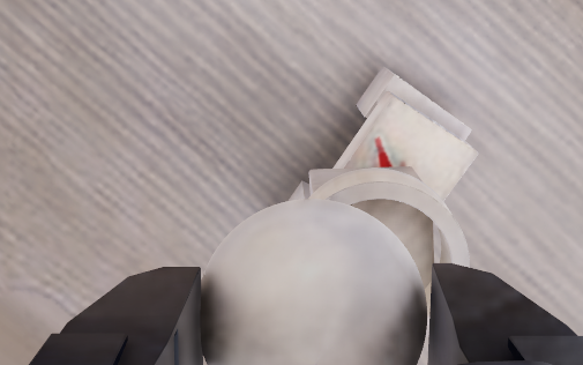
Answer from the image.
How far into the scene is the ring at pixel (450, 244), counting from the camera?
202 mm.
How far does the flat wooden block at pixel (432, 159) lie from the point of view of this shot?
Around 246 mm.
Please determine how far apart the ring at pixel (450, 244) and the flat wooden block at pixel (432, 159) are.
I get 48 mm.
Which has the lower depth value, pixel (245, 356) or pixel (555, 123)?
Pixel (245, 356) is the nearer one.
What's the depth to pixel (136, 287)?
Depth: 143 mm.
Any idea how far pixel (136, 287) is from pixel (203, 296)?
Around 15 mm, point to point.
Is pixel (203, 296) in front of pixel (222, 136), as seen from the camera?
Yes
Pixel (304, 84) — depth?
It's roughly 286 mm from the lens.
